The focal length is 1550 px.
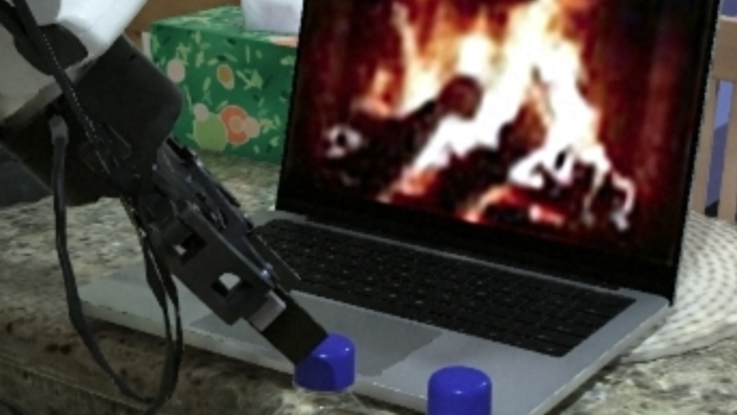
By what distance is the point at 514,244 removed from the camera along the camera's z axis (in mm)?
1034

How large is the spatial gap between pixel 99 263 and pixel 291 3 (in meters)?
0.355

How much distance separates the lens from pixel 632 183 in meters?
0.988

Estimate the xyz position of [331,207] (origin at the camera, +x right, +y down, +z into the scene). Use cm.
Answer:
(-2.6, 0.0, 110.7)

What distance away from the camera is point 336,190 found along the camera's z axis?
1105mm

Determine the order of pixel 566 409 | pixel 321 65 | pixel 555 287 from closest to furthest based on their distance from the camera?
pixel 566 409
pixel 555 287
pixel 321 65

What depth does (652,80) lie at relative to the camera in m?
0.979

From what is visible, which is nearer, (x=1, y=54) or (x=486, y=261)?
(x=1, y=54)

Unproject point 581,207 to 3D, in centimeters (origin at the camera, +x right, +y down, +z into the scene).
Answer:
(13.9, 0.0, 100.8)

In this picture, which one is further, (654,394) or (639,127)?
(639,127)

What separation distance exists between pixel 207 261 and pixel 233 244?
3.7 centimetres

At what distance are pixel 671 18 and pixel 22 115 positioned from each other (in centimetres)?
45.6

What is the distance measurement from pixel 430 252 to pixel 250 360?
0.657 ft

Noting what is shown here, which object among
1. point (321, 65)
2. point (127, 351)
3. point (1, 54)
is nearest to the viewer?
point (1, 54)

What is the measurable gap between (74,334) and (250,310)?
28.9 centimetres

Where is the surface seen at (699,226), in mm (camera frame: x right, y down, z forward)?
(250, 15, 1158)

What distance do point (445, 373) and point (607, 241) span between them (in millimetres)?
287

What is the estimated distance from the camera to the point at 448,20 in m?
1.054

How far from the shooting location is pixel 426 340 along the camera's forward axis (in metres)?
0.900

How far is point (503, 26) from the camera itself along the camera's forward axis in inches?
40.63

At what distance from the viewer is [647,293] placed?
97.9 centimetres

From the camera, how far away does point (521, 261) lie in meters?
1.032

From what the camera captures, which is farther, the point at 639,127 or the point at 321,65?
the point at 321,65
